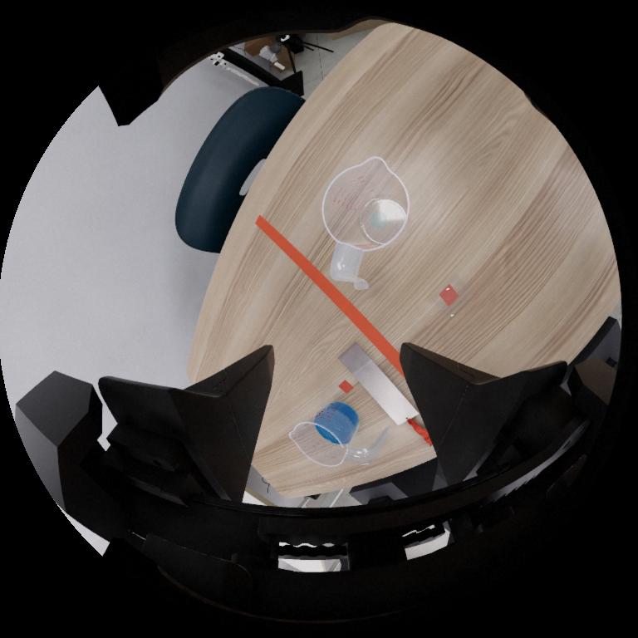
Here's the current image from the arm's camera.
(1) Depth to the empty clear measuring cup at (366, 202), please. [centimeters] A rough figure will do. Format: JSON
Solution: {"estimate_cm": 26}
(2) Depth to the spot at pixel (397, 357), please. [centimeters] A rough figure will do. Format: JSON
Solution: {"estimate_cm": 30}
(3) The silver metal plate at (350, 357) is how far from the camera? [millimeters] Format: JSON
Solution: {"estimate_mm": 337}
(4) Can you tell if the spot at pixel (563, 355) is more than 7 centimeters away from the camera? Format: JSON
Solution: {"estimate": true}
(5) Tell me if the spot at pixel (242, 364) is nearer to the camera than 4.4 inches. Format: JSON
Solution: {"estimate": true}
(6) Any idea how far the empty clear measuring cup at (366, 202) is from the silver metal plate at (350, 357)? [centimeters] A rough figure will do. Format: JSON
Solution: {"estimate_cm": 23}
